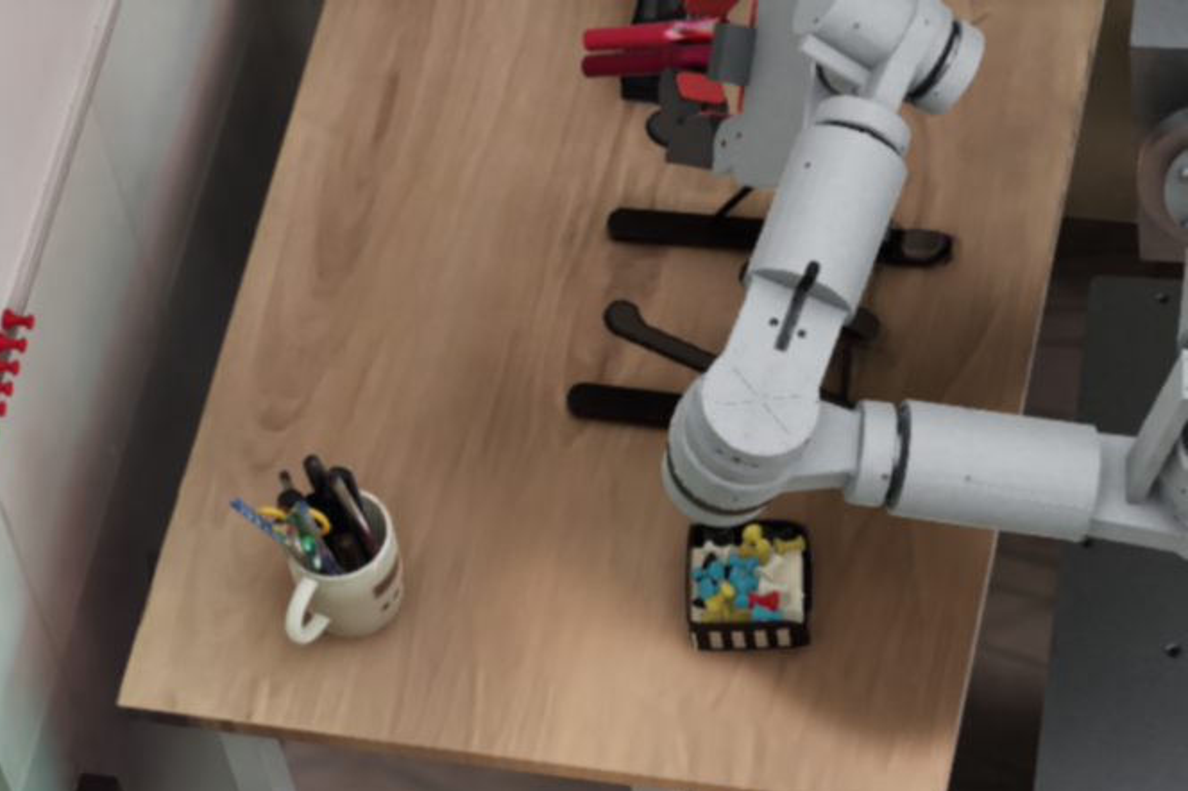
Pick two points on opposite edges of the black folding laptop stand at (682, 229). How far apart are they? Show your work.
Real size: about 10.5 cm
Opposite edges: (616, 241), (753, 218)
Apparent size = sqrt((753 - 616)^2 + (241 - 218)^2) = 139 px
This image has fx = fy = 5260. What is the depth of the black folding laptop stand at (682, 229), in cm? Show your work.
Distance = focal length * real size / apparent size = 5260 * 10.5 / 139 = 397.3 cm
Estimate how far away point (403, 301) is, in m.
3.955
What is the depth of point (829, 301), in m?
3.256
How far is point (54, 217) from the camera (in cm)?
384.7
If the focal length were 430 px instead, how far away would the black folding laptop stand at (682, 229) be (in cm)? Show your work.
Distance = focal length * real size / apparent size = 430 * 10.5 / 139 = 32.5 cm
